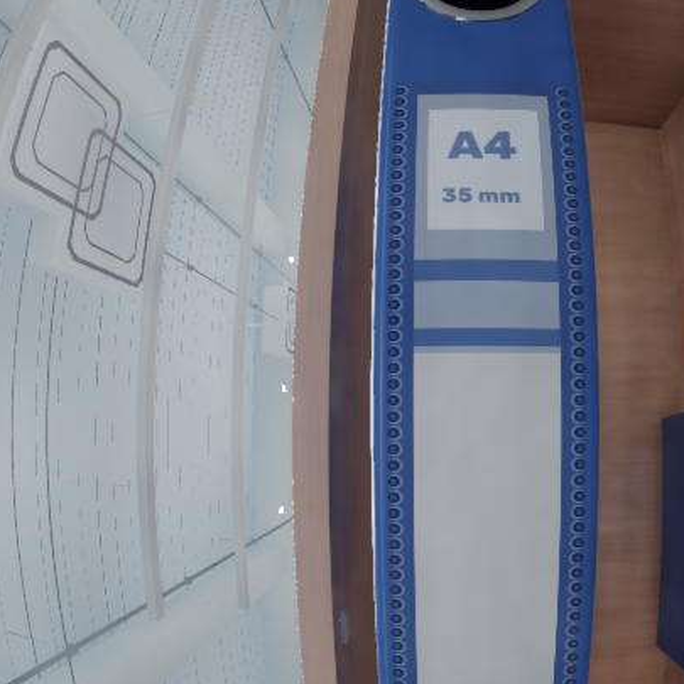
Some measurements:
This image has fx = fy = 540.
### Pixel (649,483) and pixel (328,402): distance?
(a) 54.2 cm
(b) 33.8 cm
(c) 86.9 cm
(a)

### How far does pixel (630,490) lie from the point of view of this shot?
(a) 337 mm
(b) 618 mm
(b)

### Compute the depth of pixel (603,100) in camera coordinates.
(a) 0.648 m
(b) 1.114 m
(a)

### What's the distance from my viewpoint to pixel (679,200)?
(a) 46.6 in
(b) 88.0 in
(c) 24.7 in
(c)

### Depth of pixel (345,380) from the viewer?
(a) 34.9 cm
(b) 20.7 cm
(a)

